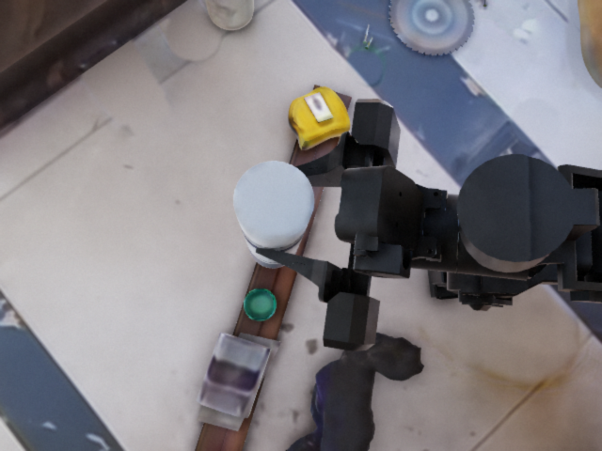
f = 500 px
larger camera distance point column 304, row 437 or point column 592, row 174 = point column 304, row 437
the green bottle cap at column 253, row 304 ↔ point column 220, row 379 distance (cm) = 9.2
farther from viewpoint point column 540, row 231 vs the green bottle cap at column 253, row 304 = green bottle cap at column 253, row 304
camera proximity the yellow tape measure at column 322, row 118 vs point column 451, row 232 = point column 451, row 232
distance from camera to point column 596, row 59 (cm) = 65.7
